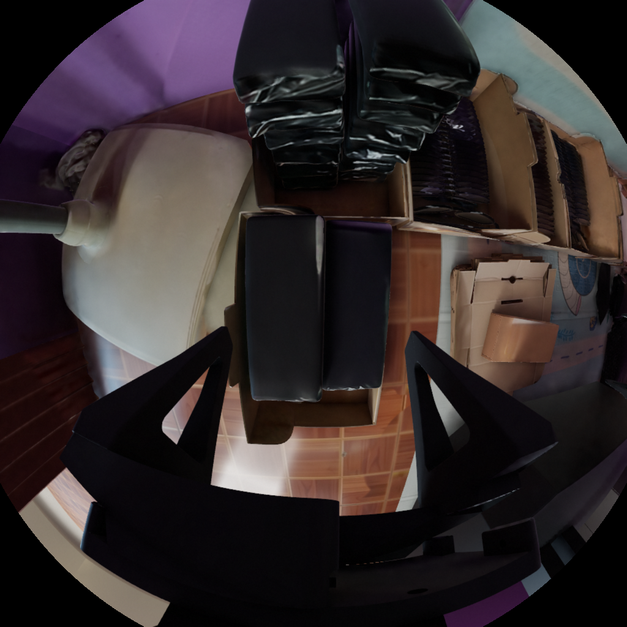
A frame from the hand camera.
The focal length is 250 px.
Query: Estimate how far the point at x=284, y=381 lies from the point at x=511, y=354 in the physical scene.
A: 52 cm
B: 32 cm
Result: B: 32 cm
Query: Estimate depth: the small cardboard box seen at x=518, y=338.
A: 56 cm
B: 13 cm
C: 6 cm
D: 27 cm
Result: D: 27 cm
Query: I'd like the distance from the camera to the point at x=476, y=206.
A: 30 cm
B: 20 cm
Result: A: 30 cm
